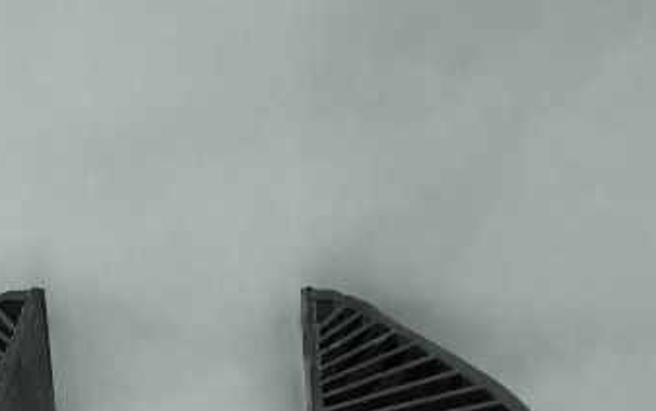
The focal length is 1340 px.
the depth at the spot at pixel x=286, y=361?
17.9 centimetres
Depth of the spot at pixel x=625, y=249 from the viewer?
17.5 centimetres
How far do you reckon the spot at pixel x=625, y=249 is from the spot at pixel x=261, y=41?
5.5 centimetres
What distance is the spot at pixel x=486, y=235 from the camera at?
17.4 centimetres
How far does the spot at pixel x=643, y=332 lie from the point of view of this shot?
18.0 centimetres
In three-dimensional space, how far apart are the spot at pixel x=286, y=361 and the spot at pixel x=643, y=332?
4.8 centimetres
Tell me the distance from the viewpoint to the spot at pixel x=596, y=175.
17.1 centimetres
